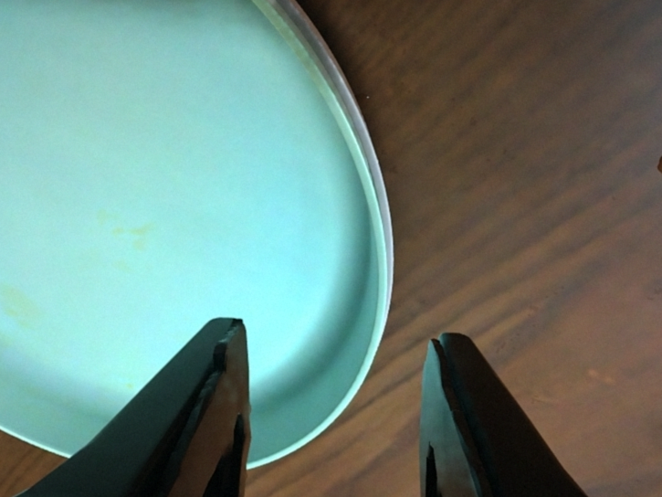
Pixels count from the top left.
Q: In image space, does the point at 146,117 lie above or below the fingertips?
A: Above.
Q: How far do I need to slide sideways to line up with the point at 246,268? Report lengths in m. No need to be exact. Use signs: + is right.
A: -0.03
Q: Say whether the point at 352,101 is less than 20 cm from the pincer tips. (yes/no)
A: Yes.
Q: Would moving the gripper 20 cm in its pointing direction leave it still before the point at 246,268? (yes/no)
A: No.
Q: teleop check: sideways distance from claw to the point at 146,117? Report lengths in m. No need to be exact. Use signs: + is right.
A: -0.05
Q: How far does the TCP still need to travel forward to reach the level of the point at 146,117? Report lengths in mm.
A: 107
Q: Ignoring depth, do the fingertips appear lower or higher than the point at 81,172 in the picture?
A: Lower.
